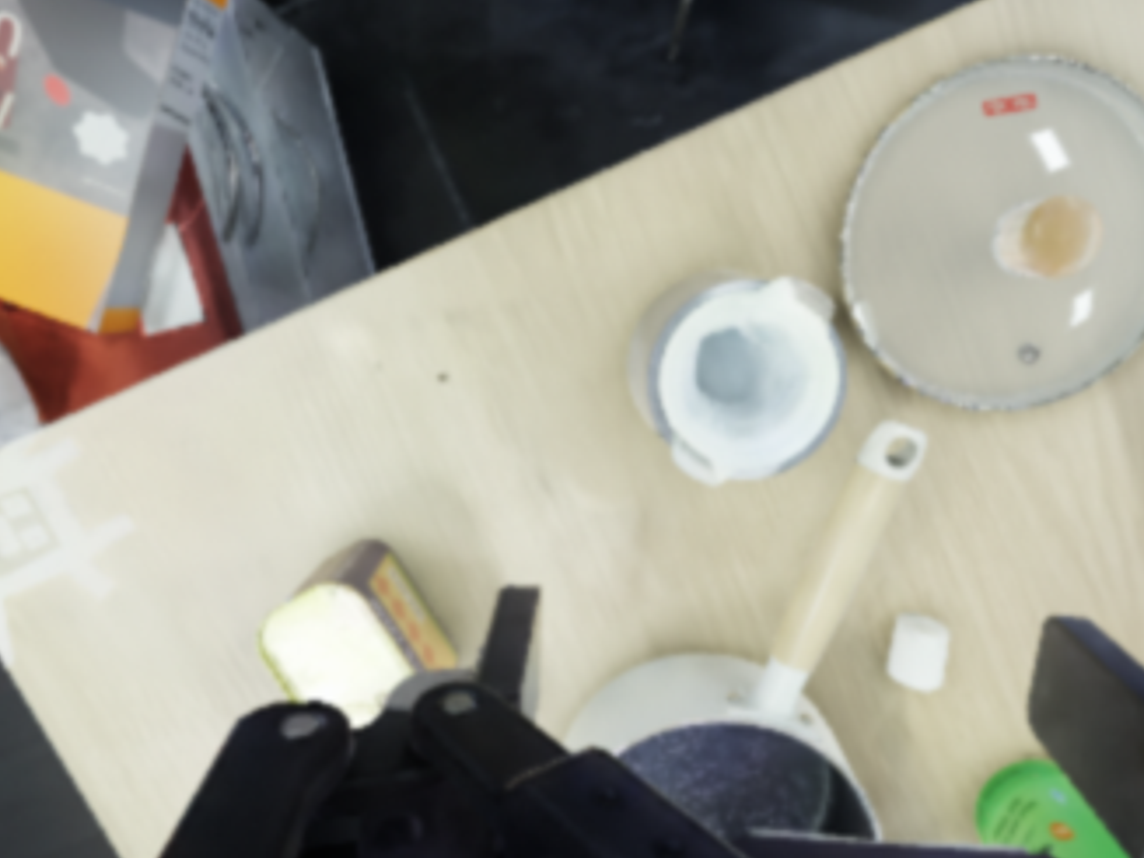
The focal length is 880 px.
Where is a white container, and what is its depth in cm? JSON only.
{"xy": [757, 351], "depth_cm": 42.6}
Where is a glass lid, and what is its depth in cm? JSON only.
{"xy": [1044, 176], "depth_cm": 41.1}
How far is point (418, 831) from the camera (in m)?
0.107
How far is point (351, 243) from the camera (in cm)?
106.9
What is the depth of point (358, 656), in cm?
40.1
